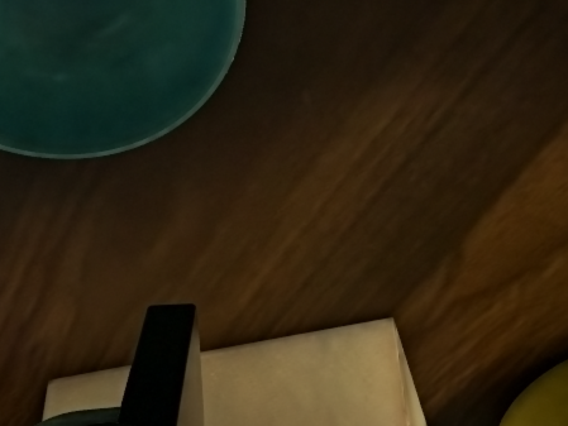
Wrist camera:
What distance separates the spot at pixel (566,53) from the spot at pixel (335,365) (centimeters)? 13.8 centimeters or so.
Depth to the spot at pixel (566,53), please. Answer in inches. Roughly 11.6 inches.
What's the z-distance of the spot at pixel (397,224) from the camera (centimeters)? The spot at pixel (397,224) sits about 34.3 centimeters away.
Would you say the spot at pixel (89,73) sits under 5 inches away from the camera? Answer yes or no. no
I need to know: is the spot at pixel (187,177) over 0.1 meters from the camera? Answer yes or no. yes
